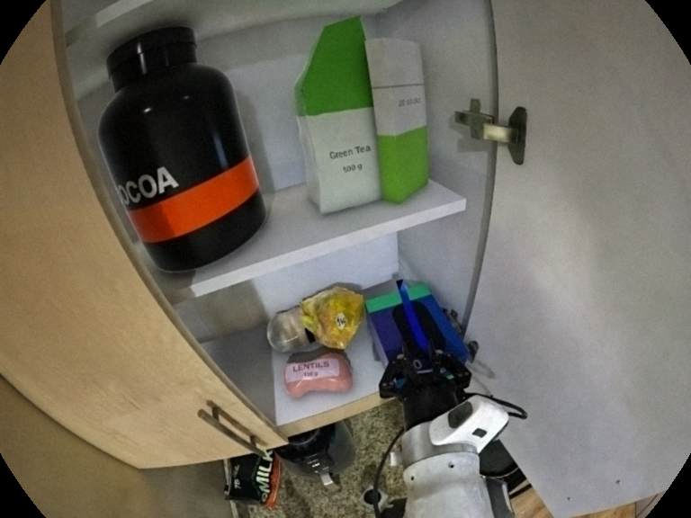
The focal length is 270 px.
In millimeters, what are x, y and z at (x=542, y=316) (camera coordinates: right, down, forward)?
(231, 67, 258)

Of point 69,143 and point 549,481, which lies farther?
point 549,481

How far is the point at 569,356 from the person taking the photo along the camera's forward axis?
222 mm

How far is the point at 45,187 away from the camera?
0.379 ft

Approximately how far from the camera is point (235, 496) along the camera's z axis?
594 millimetres

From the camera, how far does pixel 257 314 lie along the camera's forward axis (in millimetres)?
625

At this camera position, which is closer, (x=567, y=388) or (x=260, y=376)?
(x=567, y=388)

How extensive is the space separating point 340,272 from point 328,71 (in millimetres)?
446

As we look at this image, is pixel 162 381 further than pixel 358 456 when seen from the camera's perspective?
No

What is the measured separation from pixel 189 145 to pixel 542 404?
0.540m

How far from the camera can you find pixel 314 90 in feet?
0.936

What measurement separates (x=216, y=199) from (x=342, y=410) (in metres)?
0.424

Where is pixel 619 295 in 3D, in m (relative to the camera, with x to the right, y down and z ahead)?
(0.242, 0.032, 0.153)

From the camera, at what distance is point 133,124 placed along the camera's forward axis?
192 millimetres

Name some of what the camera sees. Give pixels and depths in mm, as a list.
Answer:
- pink packet [332, 378]: 460 mm

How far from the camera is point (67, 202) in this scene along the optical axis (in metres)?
0.132

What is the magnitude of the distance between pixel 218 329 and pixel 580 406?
0.717 metres

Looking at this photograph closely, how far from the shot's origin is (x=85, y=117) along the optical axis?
0.272 meters
